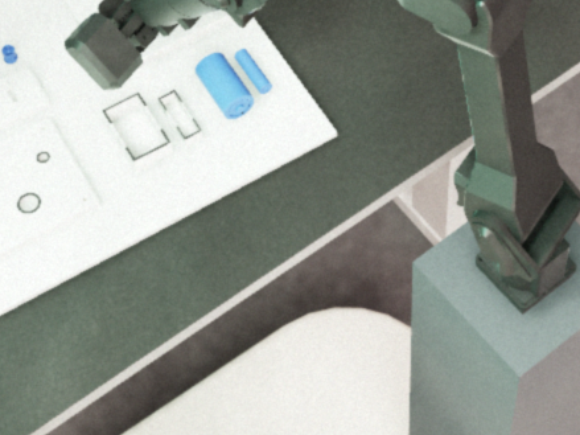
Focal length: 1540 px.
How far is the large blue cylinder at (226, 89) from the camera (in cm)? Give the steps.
Real span ~ 6.7 cm
Opposite edges: (204, 57), (244, 114)
Span in the image = sqrt((244 - 204)**2 + (114 - 57)**2) = 70 px
Depth = focal length * real span / span in the image = 1540 * 6.7 / 70 = 147.4 cm
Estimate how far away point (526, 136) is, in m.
1.197
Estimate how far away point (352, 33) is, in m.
1.514
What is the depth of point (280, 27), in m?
1.522
